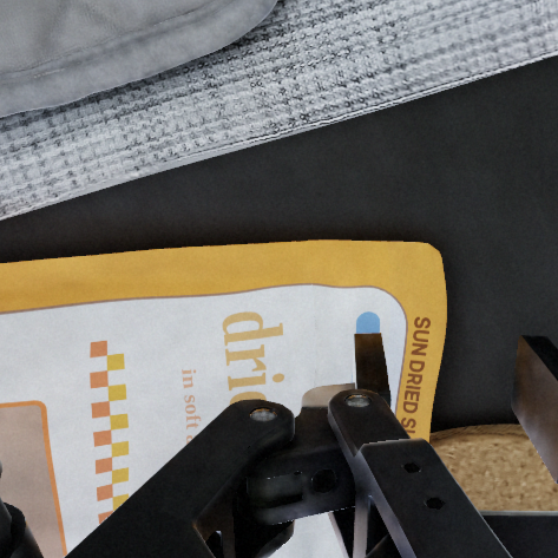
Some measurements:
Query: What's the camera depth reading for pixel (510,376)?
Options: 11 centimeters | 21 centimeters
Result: 21 centimeters
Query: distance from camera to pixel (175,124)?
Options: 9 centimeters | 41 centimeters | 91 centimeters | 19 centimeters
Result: 19 centimeters
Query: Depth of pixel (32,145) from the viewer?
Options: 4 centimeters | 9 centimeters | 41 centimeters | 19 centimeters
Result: 19 centimeters
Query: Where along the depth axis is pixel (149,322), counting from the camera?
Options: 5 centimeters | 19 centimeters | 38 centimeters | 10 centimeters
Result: 19 centimeters
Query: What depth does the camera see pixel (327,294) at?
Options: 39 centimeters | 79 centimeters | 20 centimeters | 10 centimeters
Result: 20 centimeters
